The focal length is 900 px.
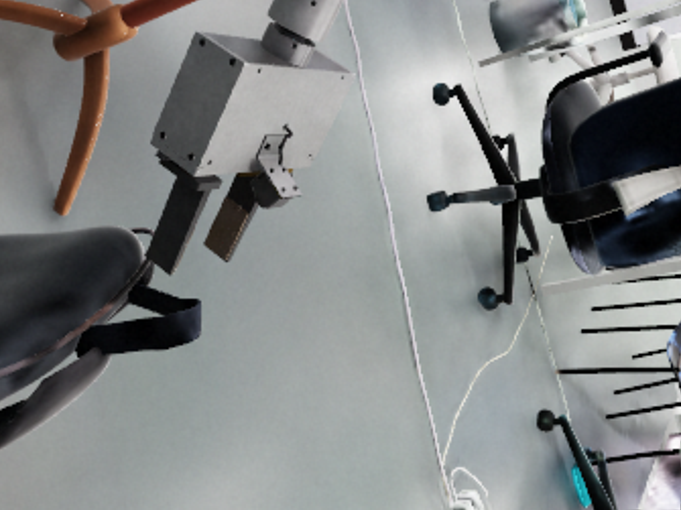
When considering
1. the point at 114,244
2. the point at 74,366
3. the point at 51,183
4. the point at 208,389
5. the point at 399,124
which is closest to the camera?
the point at 74,366

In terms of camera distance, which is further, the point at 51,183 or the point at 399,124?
the point at 399,124

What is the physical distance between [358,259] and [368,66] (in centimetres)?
56.1

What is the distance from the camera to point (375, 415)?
2.003 meters

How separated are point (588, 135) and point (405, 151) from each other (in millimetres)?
474

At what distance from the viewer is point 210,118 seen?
1.884ft

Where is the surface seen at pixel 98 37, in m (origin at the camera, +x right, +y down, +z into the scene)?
(-0.321, -0.289, 1.189)

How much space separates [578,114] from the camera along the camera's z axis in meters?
2.459

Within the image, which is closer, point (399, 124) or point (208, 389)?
point (208, 389)

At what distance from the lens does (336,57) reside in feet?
7.180

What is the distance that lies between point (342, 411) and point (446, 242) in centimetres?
79.0

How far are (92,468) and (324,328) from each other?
2.291 feet

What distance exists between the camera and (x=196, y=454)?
4.868 feet

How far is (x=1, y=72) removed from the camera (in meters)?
1.288

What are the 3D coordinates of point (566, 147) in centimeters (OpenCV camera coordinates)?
(58.6, -28.1, 234.6)

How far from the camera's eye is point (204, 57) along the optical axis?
57.1 cm

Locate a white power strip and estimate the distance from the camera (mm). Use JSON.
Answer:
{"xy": [470, 500], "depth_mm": 2214}

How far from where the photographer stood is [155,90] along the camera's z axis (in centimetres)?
157.6
